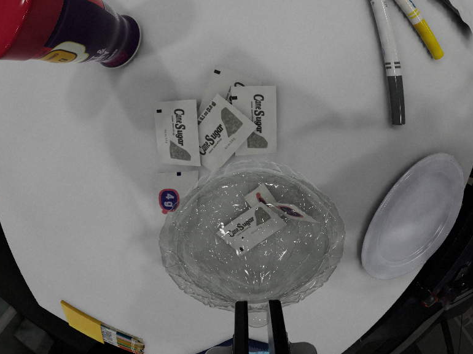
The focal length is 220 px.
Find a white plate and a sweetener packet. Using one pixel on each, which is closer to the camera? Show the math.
White plate: pixel (384, 253), depth ≈ 22.0 cm
Sweetener packet: pixel (182, 139), depth ≈ 17.5 cm
Compare the depths: 17.5 < 22.0
Closer to the camera: sweetener packet
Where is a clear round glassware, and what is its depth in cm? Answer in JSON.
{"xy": [237, 222], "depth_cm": 11.3}
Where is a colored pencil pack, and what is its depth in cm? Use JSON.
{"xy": [83, 319], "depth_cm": 26.9}
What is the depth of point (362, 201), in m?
0.199
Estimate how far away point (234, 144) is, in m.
0.175
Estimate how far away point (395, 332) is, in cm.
29.9
